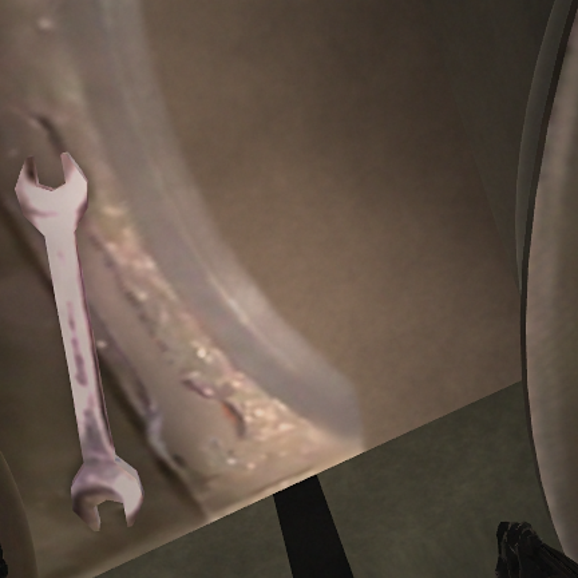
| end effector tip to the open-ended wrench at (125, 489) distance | 0.20 m |
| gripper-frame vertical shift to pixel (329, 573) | down by 0.29 m |
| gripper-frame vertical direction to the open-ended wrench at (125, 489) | down |
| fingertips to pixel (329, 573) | 0.40 m |
